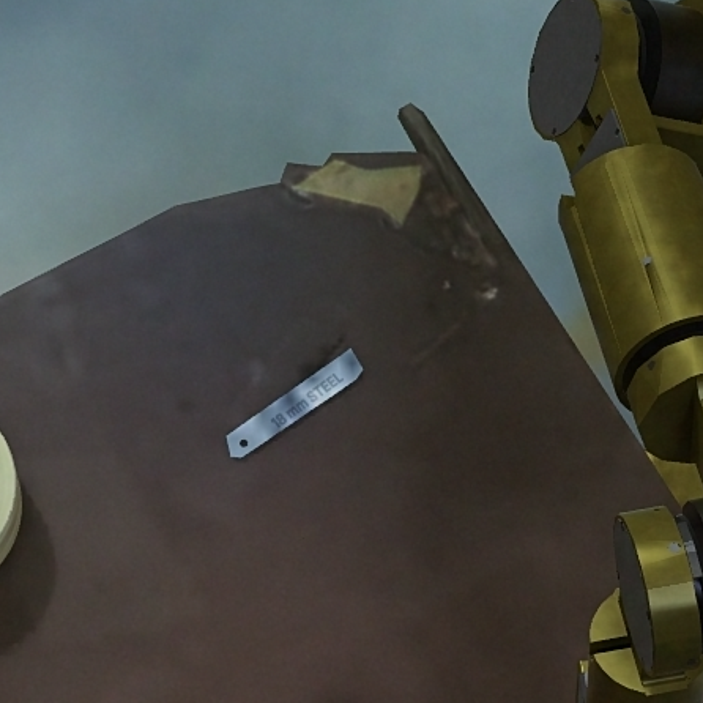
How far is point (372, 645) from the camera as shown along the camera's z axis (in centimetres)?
109.1

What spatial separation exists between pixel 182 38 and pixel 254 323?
944 millimetres

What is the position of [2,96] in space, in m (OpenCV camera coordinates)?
(-0.360, -0.263, 1.991)

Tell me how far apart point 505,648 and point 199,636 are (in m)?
0.173

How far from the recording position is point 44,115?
1.988 m

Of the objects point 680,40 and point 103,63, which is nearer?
point 680,40

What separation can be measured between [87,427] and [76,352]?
0.047 metres

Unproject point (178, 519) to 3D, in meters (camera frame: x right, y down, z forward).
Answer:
(-0.099, 0.096, 1.105)

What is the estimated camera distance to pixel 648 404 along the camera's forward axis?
781mm

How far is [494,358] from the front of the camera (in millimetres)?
1156

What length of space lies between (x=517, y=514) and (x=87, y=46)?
1.053 meters

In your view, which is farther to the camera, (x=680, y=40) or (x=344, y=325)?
(x=344, y=325)

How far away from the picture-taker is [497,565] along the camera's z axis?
3.653ft

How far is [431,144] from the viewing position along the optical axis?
3.935ft

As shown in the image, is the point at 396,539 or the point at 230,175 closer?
the point at 396,539

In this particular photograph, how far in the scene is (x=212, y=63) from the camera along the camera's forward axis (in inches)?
79.73

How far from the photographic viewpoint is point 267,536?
3.631 ft
